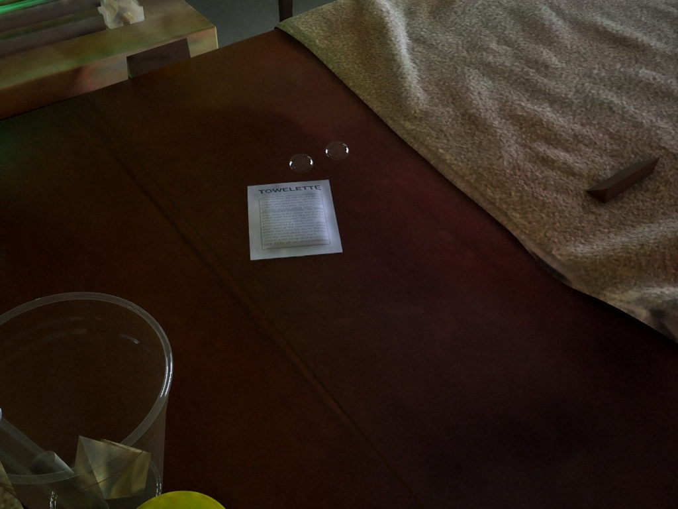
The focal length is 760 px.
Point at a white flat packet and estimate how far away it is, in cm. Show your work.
Pixel: (298, 209)
Opposite edges: (248, 223), (335, 215)
Span in the image = sqrt((335 - 248)^2 + (223 - 215)^2) = 87 px
Real span: about 6.3 cm
Depth = focal length * real span / span in the image = 760 * 6.3 / 87 = 55.0 cm
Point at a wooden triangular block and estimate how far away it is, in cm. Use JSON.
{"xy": [619, 183], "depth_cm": 55.0}
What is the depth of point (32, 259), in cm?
51.7
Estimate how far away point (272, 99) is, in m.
0.658
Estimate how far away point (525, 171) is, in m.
0.577
